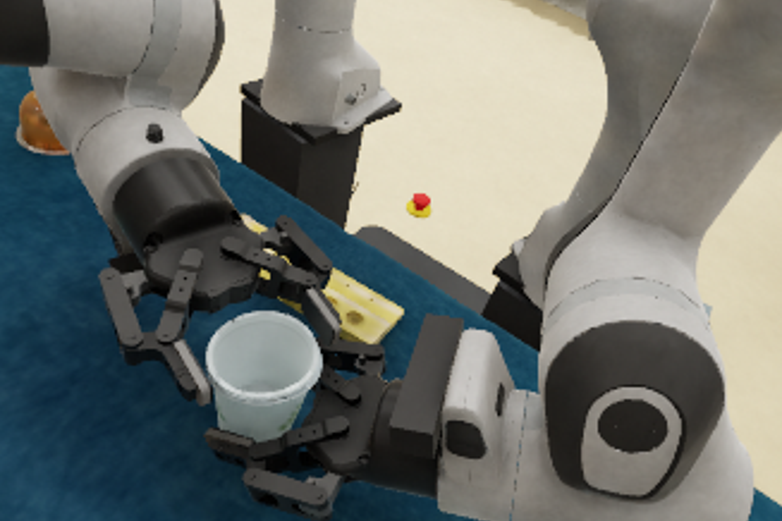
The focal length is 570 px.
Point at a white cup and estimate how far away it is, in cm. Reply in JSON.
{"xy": [261, 352], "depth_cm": 42.2}
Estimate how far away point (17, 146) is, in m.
0.697
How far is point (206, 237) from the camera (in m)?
0.393
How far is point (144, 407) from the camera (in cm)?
50.4
